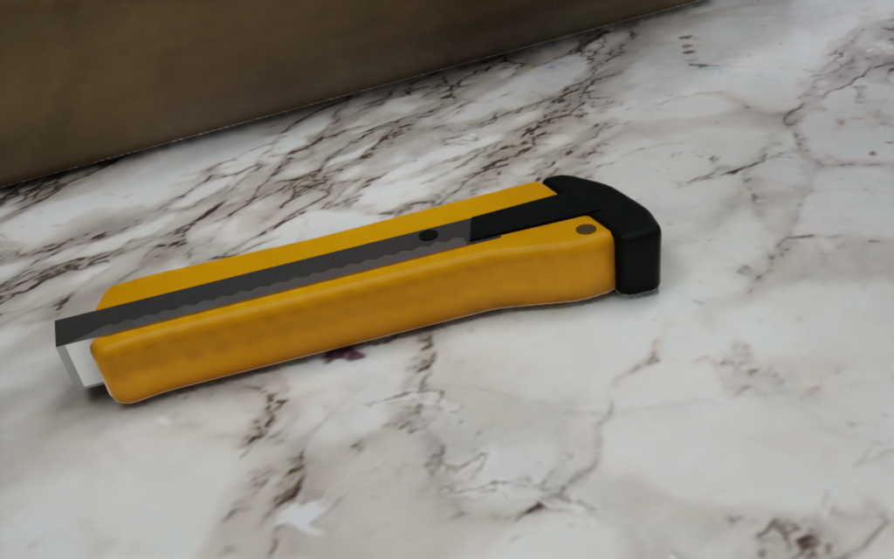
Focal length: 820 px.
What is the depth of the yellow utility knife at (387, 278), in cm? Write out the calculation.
Physical span ≈ 12.9 cm
Edges: (57, 350), (657, 221)
Span in the image = √((657 - 57)² + (350 - 221)²) = 614 px
Depth = focal length × physical span / span in the image = 820 × 12.9 / 614 = 17.2 cm
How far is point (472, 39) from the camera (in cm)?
33.1
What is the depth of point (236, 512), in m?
0.145
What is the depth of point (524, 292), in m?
0.182
